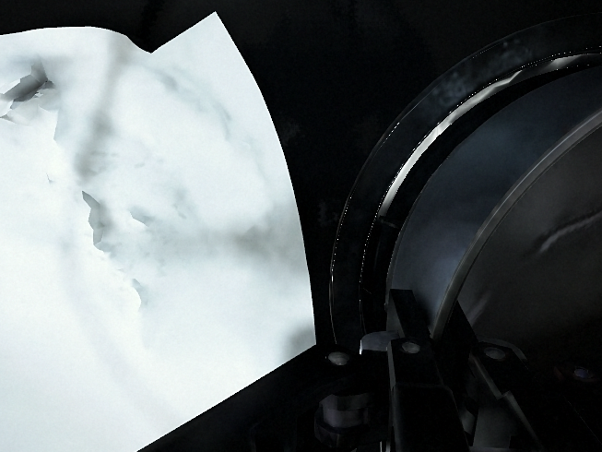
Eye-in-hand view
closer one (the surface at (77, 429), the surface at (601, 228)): the surface at (601, 228)
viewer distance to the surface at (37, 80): 191 mm
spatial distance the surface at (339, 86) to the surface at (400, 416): 144 mm
